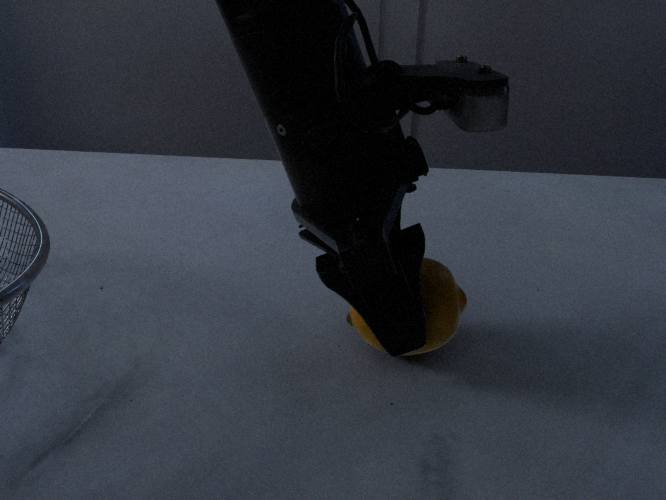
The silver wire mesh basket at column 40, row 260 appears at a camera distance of 32cm.
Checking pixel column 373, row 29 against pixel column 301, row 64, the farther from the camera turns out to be pixel column 373, row 29.
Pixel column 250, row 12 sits 28cm from the camera.
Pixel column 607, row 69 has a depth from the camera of 105cm.
